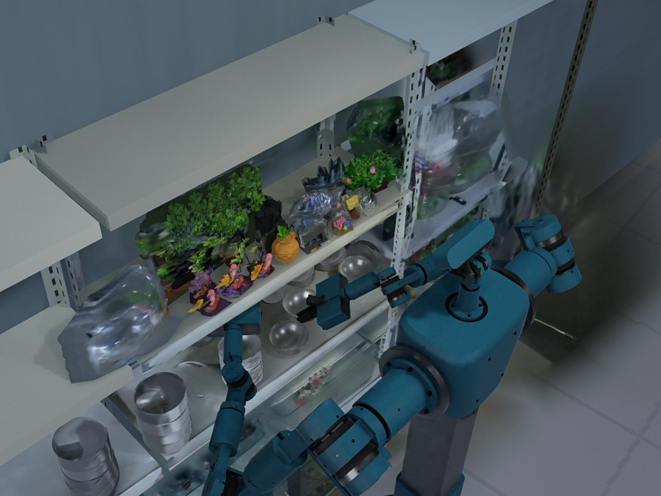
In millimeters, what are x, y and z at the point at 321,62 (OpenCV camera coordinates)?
(-22, -462, 1984)

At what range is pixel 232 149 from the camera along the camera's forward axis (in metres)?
1.704

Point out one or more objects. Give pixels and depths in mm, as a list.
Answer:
- green plant [361, 170]: 2210 mm
- steel bowl [283, 336]: 2355 mm
- colourful seahorse coral ornament [211, 307]: 1942 mm
- clear rounded container [135, 292]: 1842 mm

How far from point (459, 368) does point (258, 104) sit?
750mm

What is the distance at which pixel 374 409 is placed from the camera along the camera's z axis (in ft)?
5.151

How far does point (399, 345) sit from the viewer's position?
169.7 cm

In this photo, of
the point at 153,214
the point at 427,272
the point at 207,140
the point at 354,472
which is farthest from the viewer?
the point at 427,272

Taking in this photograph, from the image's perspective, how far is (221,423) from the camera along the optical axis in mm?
1875

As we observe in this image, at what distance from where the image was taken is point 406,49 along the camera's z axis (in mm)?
2043

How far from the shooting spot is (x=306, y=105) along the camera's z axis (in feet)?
6.028

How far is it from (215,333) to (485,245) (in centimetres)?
80.8

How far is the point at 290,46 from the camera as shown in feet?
6.690

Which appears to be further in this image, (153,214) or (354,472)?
(153,214)

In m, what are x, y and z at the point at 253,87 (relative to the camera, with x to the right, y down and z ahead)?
(-0.183, -0.380, 1.888)

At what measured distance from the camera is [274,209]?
6.793 feet

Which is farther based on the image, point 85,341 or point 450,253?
point 85,341

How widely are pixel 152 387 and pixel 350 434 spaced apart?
0.734m

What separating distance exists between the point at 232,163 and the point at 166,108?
9.08 inches
